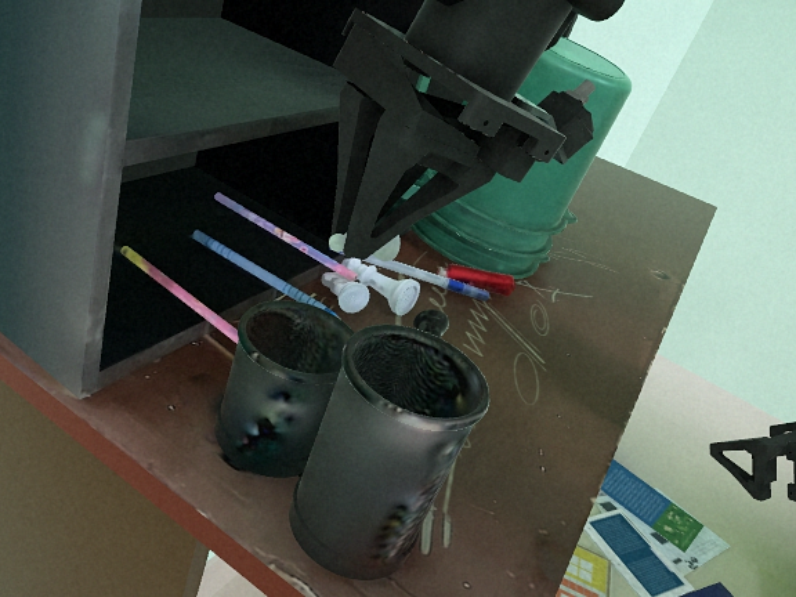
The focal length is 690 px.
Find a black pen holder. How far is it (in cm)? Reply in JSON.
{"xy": [358, 404], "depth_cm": 27.8}
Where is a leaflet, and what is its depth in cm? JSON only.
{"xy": [676, 554], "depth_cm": 190.7}
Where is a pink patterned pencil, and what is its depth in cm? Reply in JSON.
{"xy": [131, 253], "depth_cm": 46.4}
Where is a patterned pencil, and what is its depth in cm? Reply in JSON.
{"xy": [285, 235], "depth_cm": 54.3}
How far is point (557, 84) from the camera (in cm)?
53.1
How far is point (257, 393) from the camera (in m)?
0.33
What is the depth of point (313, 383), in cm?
32.1
